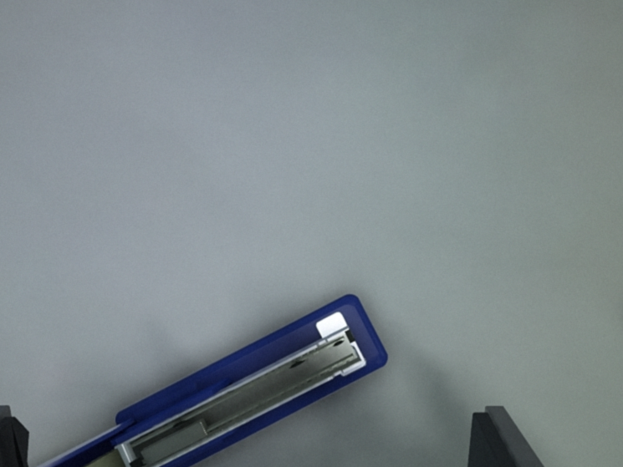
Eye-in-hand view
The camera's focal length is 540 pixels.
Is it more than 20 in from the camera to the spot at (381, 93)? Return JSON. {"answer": false}
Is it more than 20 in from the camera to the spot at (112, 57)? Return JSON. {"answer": false}
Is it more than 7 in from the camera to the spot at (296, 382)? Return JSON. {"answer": true}
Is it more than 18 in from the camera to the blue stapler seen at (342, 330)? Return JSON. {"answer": false}
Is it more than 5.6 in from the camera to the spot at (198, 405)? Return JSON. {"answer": true}
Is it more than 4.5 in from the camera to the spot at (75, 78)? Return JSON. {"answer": true}
